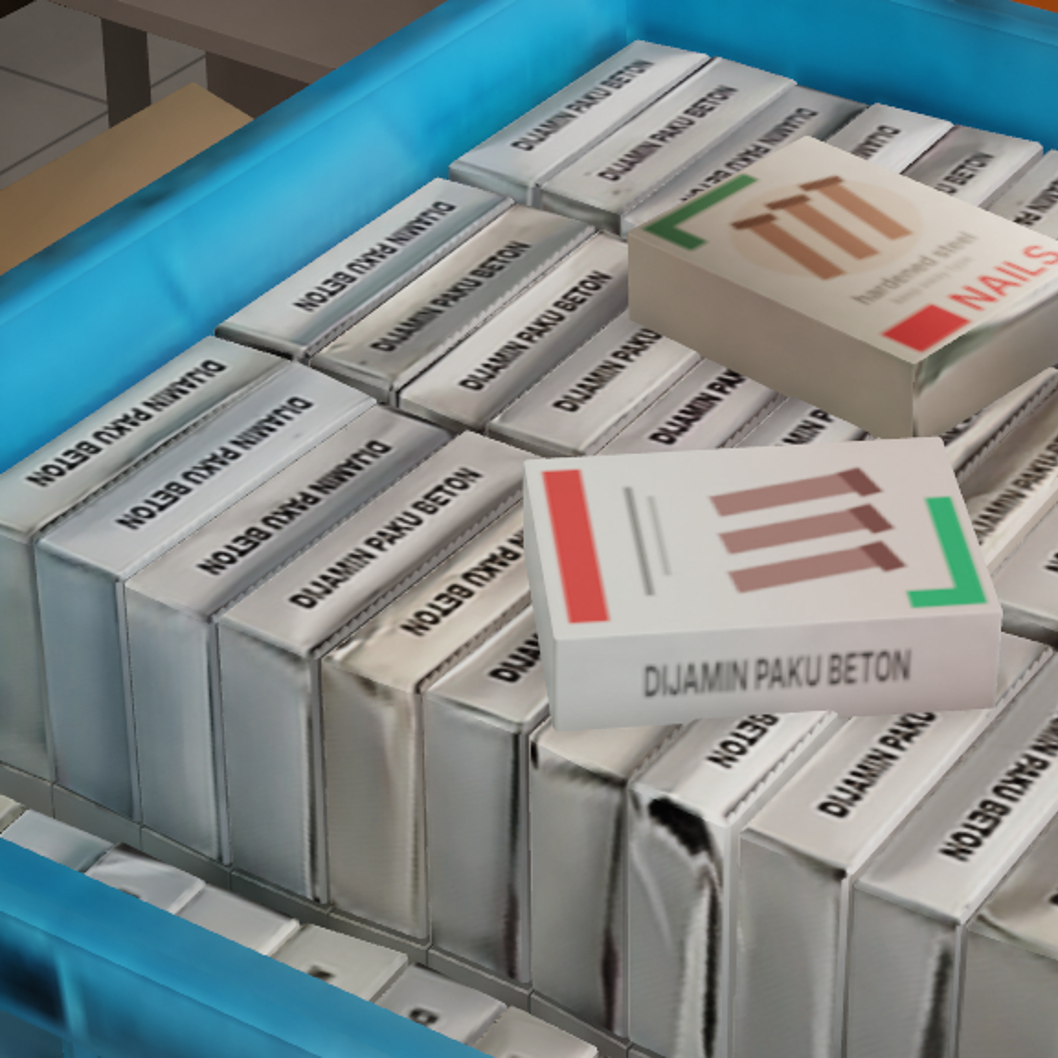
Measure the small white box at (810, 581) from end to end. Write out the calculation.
True span ≈ 9.4 cm
Edges: (530, 597), (988, 571)
Apparent span = √((988 - 530)² + (597 - 571)²) = 459 px
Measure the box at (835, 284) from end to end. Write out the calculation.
True span ≈ 9.8 cm
Edges: (663, 211), (1041, 371)
Apparent span = √((1041 - 663)² + (371 - 211)²) = 410 px
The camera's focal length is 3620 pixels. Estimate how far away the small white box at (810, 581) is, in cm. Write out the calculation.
Distance = focal length · true span / apparent span = 3620 · 9.4 / 459 = 74.1 cm
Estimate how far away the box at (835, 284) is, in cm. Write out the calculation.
Distance = focal length · true span / apparent span = 3620 · 9.8 / 410 = 86.5 cm
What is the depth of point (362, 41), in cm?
200.4
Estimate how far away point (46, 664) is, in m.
0.81
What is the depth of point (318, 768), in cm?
77.1
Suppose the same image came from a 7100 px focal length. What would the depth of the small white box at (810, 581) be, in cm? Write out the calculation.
Distance = focal length · true span / apparent span = 7100 · 9.4 / 459 = 145.4 cm
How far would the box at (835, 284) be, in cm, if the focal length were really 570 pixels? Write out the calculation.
Distance = focal length · true span / apparent span = 570 · 9.8 / 410 = 13.6 cm
